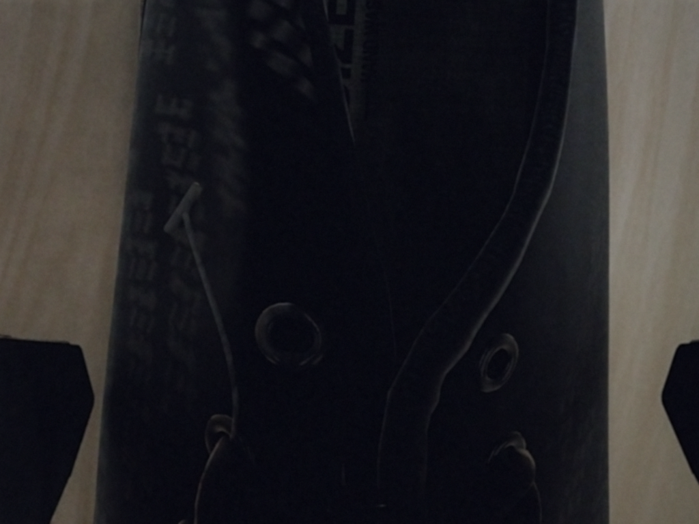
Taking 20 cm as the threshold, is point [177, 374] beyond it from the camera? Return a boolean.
false

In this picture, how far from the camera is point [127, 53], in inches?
approx. 7.0 in

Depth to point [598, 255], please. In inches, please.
approx. 4.5 in

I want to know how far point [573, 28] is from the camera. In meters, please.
approx. 0.080 m

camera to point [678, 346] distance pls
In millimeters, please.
approx. 116 mm

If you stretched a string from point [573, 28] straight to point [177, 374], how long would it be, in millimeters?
approx. 61 mm

